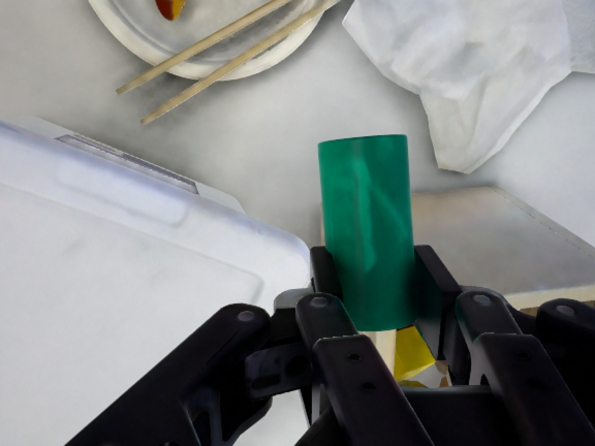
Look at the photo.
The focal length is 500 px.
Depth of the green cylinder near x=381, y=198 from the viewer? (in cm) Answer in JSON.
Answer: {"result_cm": 15.1}
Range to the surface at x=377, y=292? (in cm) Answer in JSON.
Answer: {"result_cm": 15.4}
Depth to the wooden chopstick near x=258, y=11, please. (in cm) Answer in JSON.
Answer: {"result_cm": 28.9}
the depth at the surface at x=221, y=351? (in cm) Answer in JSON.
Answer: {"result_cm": 10.7}
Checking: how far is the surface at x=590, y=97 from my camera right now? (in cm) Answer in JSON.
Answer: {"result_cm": 36.8}
